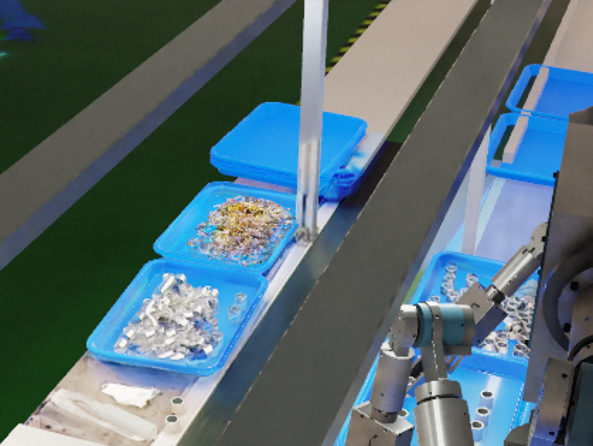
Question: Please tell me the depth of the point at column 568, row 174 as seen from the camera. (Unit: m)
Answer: 1.48 m

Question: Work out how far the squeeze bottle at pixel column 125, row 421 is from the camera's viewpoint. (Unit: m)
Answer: 2.11 m

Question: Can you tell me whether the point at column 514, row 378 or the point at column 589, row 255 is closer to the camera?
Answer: The point at column 589, row 255

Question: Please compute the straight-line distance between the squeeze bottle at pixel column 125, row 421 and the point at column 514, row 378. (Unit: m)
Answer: 0.73 m

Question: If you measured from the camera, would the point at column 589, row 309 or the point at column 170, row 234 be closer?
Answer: The point at column 589, row 309

